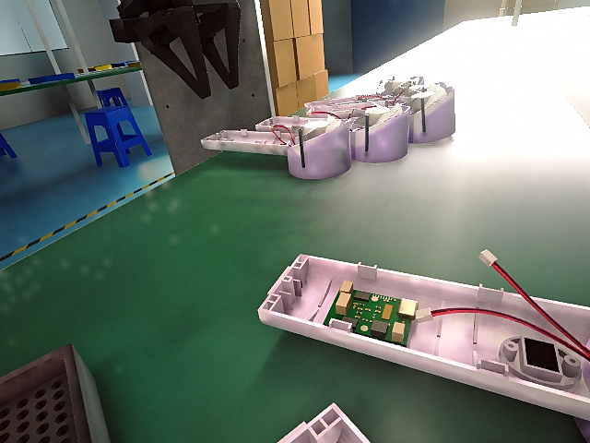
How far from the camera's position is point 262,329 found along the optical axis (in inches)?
6.52

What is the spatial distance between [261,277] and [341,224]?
0.07m

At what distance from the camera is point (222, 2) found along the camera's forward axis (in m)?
0.34

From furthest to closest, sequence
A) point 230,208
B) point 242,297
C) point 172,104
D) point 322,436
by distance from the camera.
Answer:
point 172,104 > point 230,208 > point 242,297 > point 322,436

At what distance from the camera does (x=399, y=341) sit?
0.401ft

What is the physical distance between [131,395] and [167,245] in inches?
4.82

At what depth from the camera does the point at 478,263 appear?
190mm

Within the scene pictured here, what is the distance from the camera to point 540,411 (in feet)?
0.39

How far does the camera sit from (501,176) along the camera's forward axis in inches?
11.08

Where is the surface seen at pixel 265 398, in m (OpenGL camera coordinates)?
(-0.012, -0.070, -0.134)

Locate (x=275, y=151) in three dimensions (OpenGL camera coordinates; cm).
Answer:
(-2.0, 7.1, -34.4)

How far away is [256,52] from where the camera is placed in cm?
50.0

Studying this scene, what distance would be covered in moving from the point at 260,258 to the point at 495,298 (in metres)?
0.13

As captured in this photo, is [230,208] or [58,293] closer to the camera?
[58,293]

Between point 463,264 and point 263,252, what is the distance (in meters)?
0.12

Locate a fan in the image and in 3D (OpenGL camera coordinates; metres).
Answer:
(318, 161), at (0.022, 0.056, -0.312)

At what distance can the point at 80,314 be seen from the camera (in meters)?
0.19

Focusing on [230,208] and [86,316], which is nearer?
[86,316]
